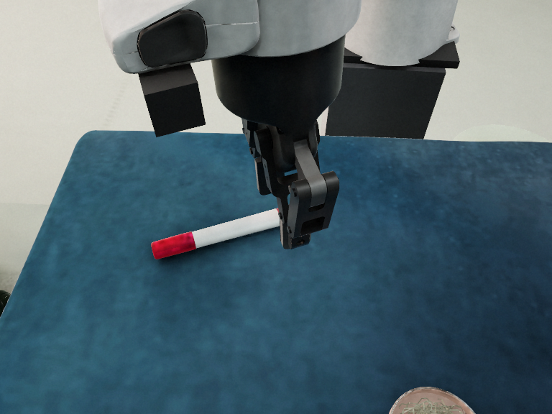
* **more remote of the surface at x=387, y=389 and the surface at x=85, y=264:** the surface at x=85, y=264
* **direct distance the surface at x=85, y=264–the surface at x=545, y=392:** 37.8 cm
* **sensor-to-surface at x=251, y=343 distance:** 37.6 cm
